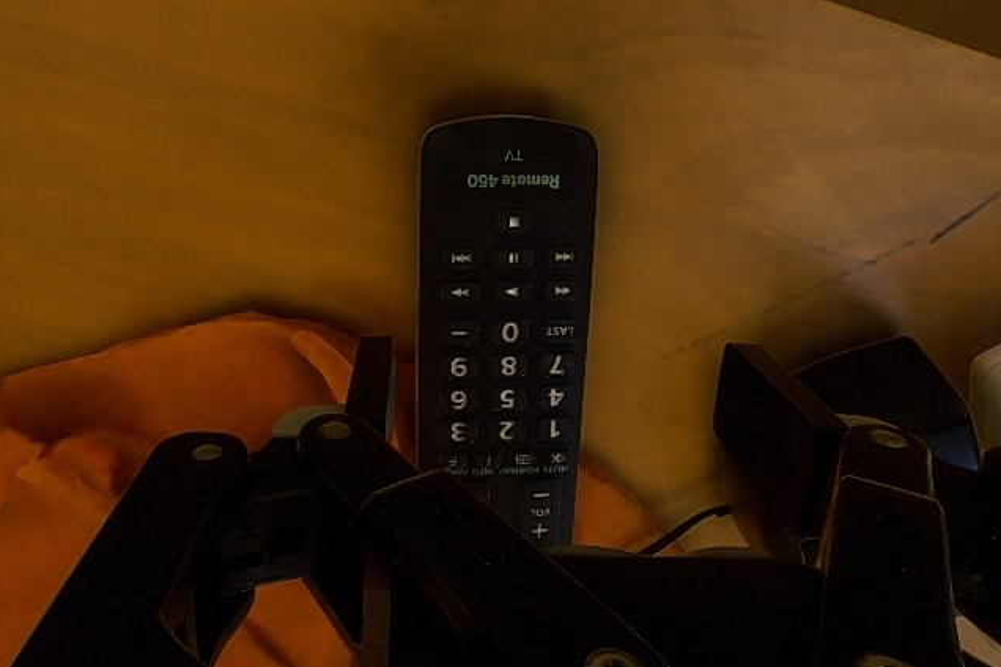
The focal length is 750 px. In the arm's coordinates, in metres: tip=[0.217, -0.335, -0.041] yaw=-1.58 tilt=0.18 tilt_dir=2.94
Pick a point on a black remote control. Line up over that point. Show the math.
Black remote control: at (524, 340)
Going straight down, the gripper lands at: (527, 266)
Offset right in the picture ≈ 0.000 m
Offset up in the picture ≈ -0.021 m
Picture right, in the arm's axes = (cos(yaw), sin(yaw)) = (cos(-1.58), sin(-1.58)) = (-0.009, -1.000)
Picture up, in the arm's axes = (-sin(yaw), cos(yaw)) = (1.000, -0.009)
Move = offset right × picture right + offset up × picture up = 0.000 × (-0.009, -1.000) + (-0.021) × (1.000, -0.009) = (-0.021, 0.000) m
New position = tip + move = (0.217, -0.335) + (-0.021, 0.000) = (0.196, -0.335) m
Distance to move = √((-0.021)² + 0.000²) = 0.021 m
Already lined up (within 0.02 m)? 0.021 ≥ 0.02, so no
